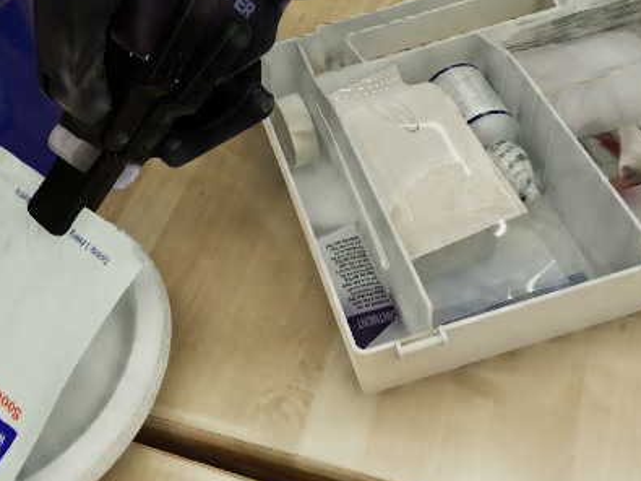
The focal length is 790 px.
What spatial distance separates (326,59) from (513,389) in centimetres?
21.2

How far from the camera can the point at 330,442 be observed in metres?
0.328

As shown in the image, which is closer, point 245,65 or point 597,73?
point 245,65

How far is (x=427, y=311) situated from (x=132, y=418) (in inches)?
4.78

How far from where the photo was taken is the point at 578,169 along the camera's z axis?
1.140 feet

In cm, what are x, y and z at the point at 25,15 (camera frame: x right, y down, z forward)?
(-13.7, -10.4, 35.3)

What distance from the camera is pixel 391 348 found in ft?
1.008

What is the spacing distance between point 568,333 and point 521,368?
0.089ft

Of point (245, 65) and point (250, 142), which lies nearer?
point (245, 65)

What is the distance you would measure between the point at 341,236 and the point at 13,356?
16.6 centimetres

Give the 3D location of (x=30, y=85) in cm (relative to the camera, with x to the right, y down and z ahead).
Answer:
(-14.1, -7.5, 37.3)

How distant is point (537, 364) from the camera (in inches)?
13.42

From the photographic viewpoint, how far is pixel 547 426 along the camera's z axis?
324mm

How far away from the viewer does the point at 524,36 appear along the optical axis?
0.424 metres

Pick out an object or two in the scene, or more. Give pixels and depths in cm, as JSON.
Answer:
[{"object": "white compartment tray", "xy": [568, 194], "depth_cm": 36.5}]

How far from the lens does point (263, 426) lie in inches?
13.17

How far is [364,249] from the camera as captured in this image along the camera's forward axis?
380mm
